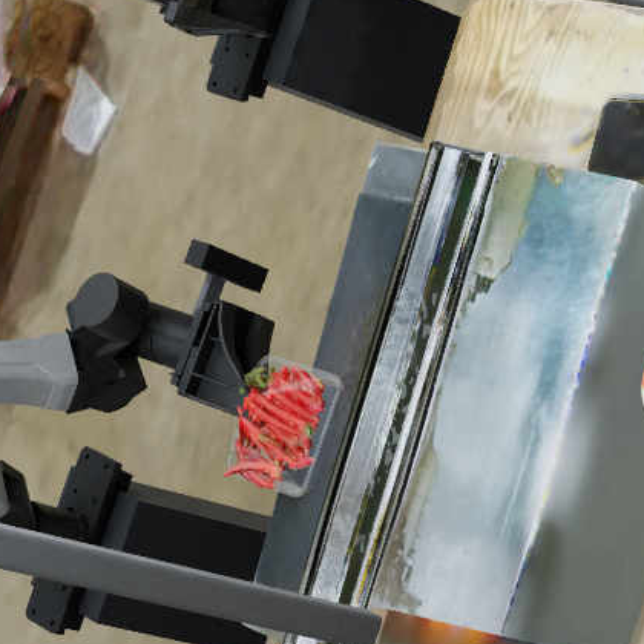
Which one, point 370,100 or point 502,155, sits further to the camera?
point 370,100

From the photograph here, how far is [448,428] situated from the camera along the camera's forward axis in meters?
2.57

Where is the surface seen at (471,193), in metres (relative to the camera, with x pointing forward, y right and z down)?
(2.640, 0.134, -0.114)

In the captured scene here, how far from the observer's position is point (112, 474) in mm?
3180

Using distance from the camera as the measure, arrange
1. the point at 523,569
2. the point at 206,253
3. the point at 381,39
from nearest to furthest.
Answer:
the point at 523,569, the point at 206,253, the point at 381,39

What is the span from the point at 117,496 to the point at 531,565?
2.714 ft

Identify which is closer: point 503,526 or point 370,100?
point 503,526

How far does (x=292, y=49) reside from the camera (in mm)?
3150

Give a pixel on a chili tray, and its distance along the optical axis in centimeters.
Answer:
(258,448), 279.7 centimeters

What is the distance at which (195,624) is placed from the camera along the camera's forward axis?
3.25 meters

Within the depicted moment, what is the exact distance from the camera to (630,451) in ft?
8.26

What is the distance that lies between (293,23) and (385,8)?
112mm

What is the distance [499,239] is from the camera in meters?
2.57

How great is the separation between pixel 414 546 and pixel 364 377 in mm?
185

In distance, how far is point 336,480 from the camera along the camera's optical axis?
2673 millimetres

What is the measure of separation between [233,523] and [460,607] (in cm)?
78.1

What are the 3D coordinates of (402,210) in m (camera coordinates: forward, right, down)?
(2.762, 0.075, -0.104)

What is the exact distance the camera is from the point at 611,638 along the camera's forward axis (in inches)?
100.13
